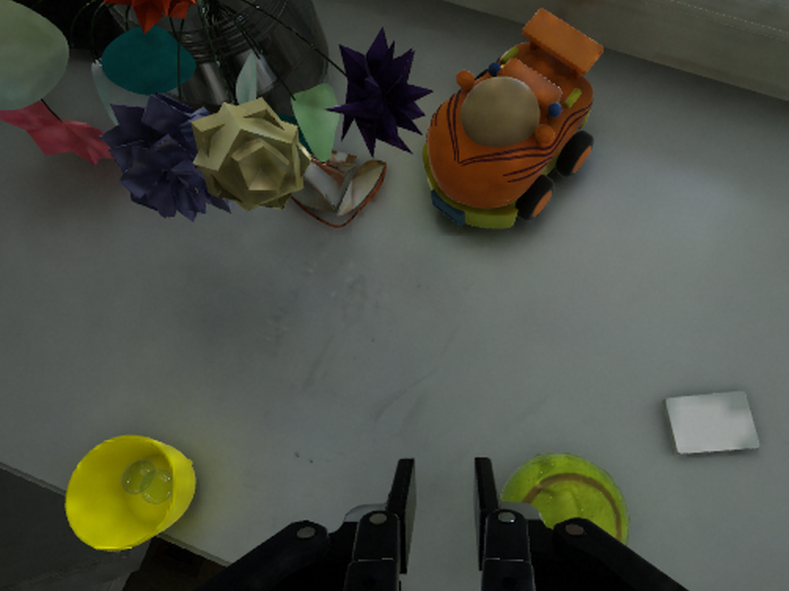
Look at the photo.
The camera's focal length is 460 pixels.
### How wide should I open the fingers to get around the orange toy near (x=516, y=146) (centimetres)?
approx. 8.9 cm

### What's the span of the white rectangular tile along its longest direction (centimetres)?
approx. 5.1 cm

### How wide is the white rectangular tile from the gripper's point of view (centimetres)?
approx. 3.3 cm

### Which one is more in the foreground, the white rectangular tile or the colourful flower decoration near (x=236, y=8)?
the white rectangular tile

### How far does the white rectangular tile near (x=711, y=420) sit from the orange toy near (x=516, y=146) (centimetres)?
approx. 19.6 cm

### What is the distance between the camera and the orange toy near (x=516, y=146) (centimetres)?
approx. 25.7 cm

